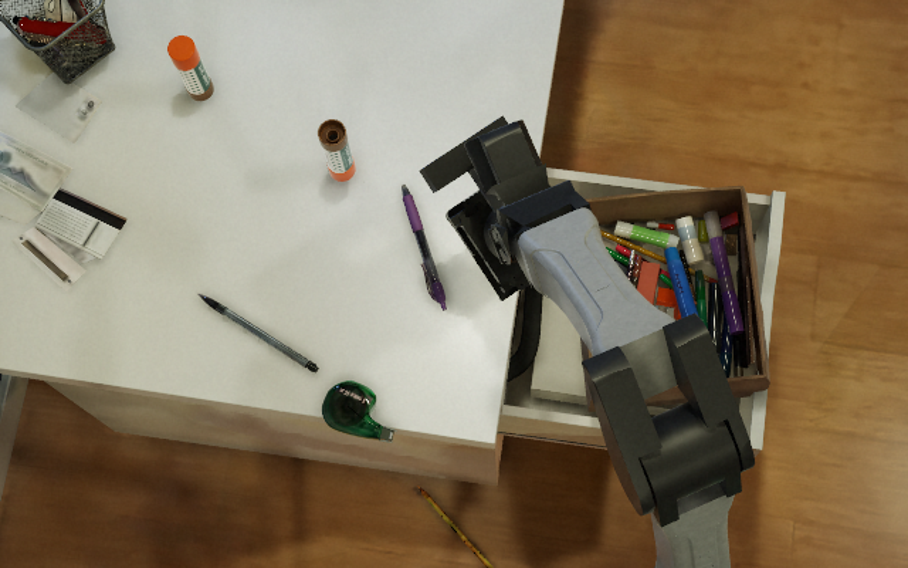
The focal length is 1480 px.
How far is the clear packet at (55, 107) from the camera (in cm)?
162.5
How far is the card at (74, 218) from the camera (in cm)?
166.0
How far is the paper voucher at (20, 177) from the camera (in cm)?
159.6
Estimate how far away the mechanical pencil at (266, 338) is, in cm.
157.4
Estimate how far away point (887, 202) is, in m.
2.31
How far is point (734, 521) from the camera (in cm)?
218.4
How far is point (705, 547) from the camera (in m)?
1.14
